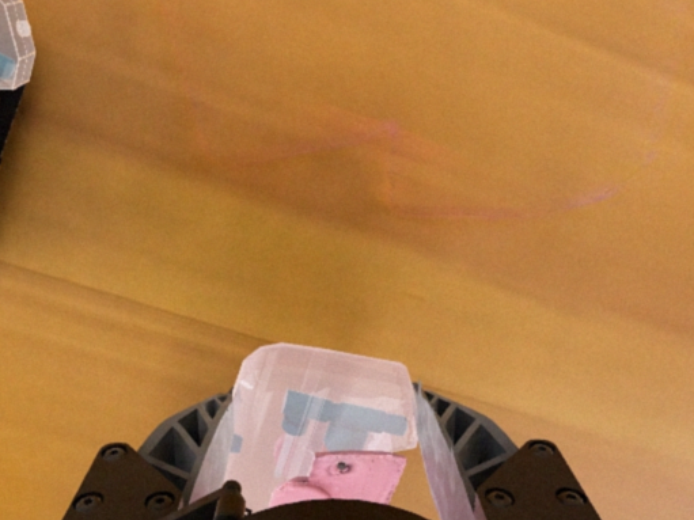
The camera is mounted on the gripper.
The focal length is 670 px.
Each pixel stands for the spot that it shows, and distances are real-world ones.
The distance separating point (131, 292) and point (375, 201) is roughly 9 cm.
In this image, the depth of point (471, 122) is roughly 22 cm.
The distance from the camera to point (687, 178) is 23 cm.
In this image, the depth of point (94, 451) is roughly 27 cm.
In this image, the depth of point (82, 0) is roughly 20 cm.
